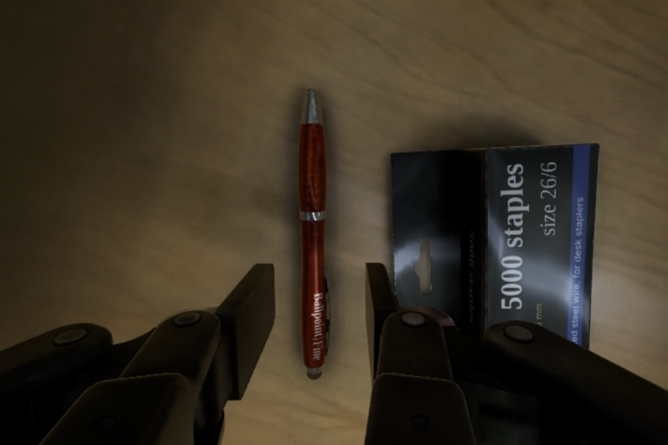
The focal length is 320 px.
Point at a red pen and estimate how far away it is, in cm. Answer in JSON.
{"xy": [310, 202], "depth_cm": 13.9}
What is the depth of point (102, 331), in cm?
6.1
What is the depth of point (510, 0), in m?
0.14
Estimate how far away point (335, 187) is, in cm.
15.1
